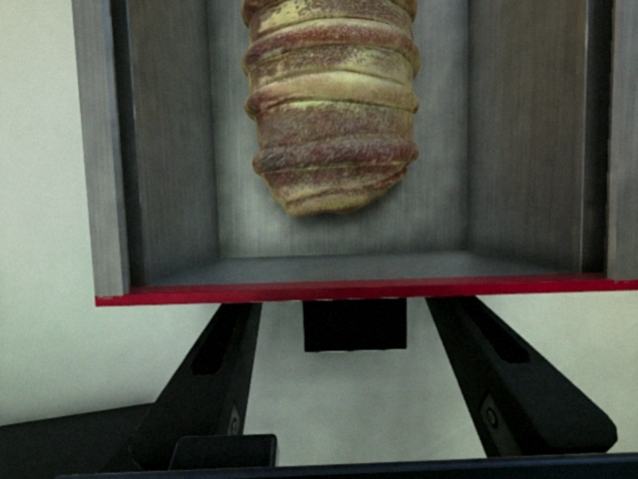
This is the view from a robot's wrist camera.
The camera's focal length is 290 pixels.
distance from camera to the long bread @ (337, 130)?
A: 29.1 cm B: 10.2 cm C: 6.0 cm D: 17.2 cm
B
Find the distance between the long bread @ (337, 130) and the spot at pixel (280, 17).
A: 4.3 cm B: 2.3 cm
A
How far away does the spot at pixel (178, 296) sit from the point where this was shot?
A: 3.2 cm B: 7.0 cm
B
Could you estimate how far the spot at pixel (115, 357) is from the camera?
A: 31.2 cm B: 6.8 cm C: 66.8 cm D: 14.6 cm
D
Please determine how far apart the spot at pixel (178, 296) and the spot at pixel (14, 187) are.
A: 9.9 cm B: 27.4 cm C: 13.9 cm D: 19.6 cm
C
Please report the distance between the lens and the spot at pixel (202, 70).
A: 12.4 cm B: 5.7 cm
A
